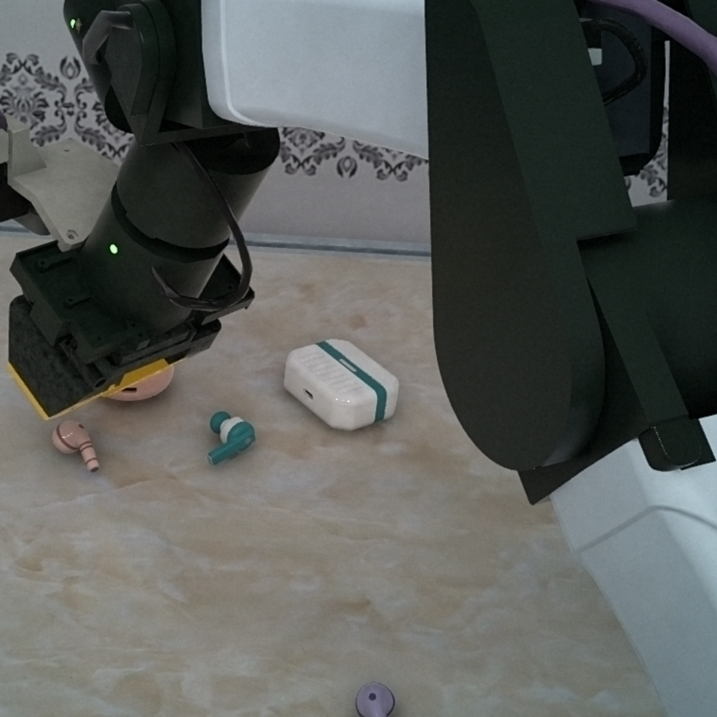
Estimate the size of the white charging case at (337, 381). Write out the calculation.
True size ≈ 6.4 cm
Edges: (295, 349), (385, 418)
Apparent size = sqrt((385 - 295)^2 + (418 - 349)^2) = 113 px
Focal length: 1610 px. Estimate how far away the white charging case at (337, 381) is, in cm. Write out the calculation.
Depth = focal length * true size / apparent size = 1610 * 6.4 / 113 = 91.2 cm
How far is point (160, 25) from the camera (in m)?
0.600
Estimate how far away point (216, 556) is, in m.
0.773
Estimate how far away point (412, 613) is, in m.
0.748
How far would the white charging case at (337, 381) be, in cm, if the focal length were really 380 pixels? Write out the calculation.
Depth = focal length * true size / apparent size = 380 * 6.4 / 113 = 21.5 cm
